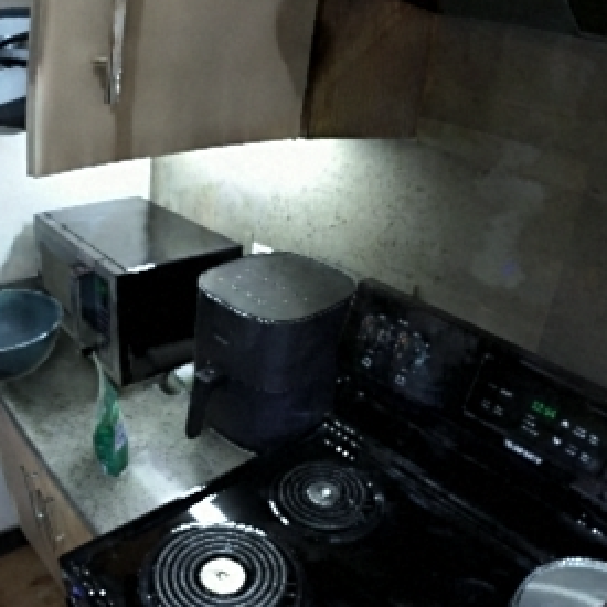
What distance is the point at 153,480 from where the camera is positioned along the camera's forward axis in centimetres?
93.6

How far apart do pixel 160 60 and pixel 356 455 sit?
0.732 meters

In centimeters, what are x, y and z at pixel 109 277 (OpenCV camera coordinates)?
(-37.3, -5.3, 104.0)

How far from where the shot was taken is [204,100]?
1.917 feet

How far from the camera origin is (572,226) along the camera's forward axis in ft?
2.550

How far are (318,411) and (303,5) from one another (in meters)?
0.711

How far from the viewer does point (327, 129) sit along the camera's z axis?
2.536 ft

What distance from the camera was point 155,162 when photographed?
1530mm

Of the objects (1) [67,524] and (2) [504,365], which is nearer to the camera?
(2) [504,365]

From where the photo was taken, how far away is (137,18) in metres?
0.470

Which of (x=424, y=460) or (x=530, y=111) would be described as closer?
(x=530, y=111)

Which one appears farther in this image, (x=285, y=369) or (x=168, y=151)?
(x=285, y=369)

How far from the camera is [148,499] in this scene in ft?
2.922

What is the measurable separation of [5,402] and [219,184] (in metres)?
0.710

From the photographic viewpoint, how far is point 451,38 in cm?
83.7

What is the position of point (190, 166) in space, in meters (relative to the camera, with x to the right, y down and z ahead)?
(-0.292, -0.355, 1.415)

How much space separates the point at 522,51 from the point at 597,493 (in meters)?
0.664

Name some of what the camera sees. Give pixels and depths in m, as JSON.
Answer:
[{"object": "blue bowl", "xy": [5, 323], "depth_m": 1.257}, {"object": "black air fryer", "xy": [261, 314], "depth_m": 0.926}]
